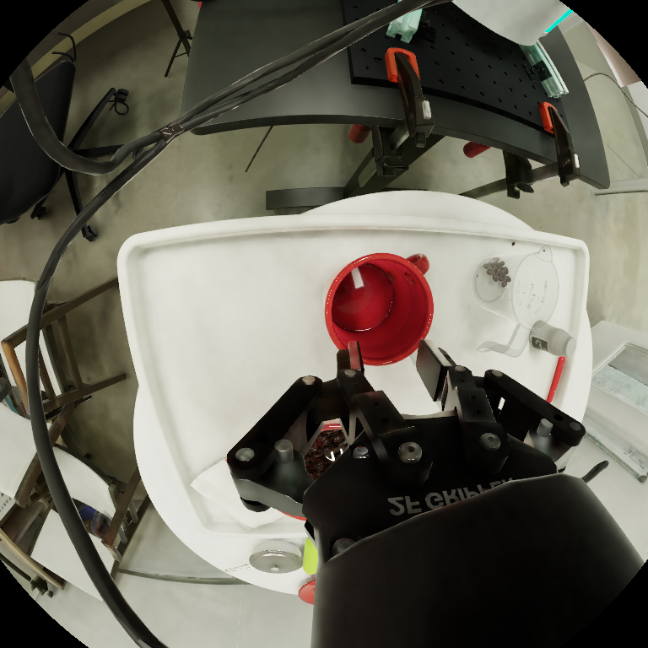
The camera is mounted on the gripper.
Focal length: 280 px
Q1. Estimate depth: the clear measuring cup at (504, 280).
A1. about 229 millimetres

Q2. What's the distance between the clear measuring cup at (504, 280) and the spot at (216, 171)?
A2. about 1014 millimetres

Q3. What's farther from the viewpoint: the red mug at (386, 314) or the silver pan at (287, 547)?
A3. the silver pan

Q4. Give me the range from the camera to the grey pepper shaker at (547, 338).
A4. about 294 millimetres

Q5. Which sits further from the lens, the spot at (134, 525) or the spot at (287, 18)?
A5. the spot at (134, 525)

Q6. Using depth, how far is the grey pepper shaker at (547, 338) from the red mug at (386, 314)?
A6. about 243 millimetres

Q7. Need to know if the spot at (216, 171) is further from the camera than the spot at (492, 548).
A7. yes

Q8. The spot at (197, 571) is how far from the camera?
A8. about 716 millimetres

